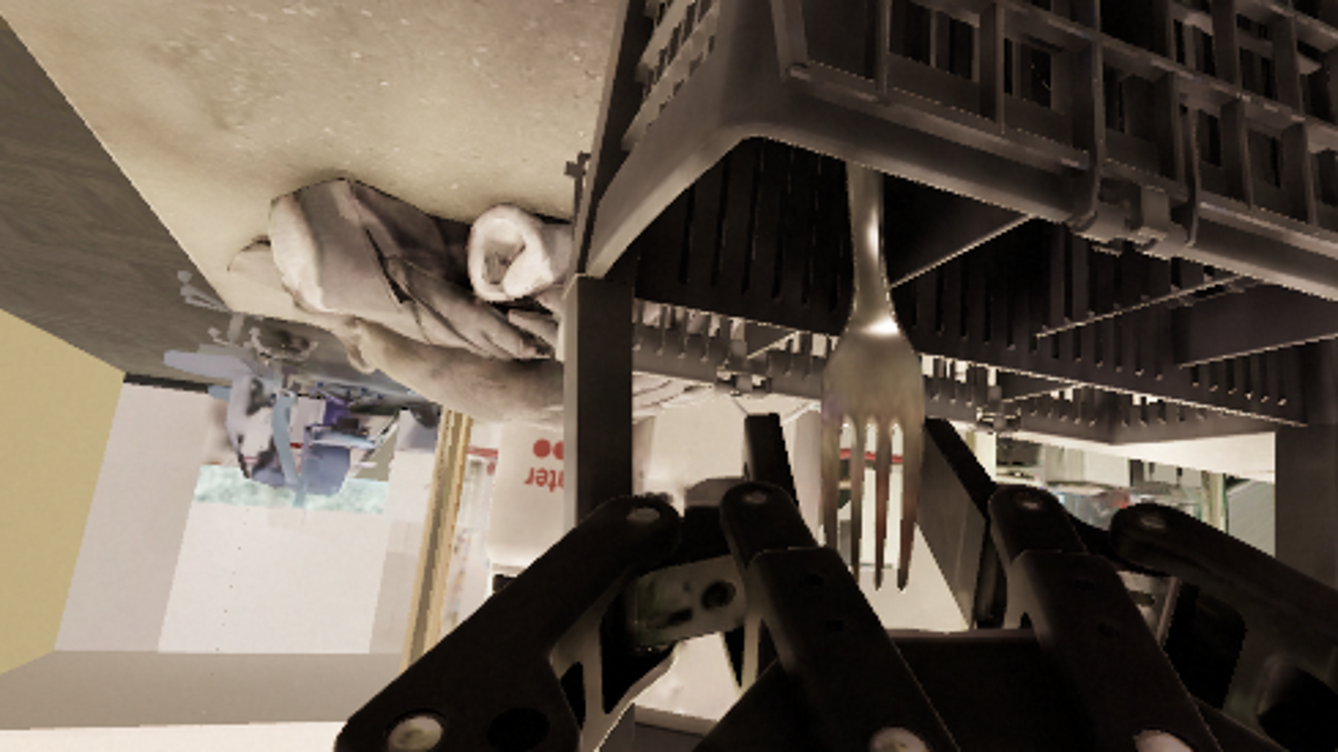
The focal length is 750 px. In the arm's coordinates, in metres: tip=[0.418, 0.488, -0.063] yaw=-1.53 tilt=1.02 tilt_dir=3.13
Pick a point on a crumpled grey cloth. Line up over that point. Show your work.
Crumpled grey cloth: pixel (428, 274)
Going straight down, the gripper lands at: (850, 308)
Gap right in the image ≈ -0.196 m
Gap up in the image ≈ -0.239 m, after correcting for the viewing angle (in raw pixels, the point is above the landing spot)
Image right, in the arm's axes = (cos(yaw), sin(yaw)) = (cos(-1.53), sin(-1.53)) = (0.041, -0.999)
Image up, in the arm's axes = (-sin(yaw), cos(yaw)) = (0.999, 0.041)
Move = gap right × image right + gap up × image up = -0.196 × (0.041, -0.999) + (-0.239) × (0.999, 0.041) = (-0.247, 0.186) m
Goal = tip + move = (0.418, 0.488) + (-0.247, 0.186) = (0.171, 0.674) m
Length of the move = √((-0.247)² + 0.186²) = 0.309 m
Lined up before the move (within 0.02 m)? 0.309 ≥ 0.02, so no
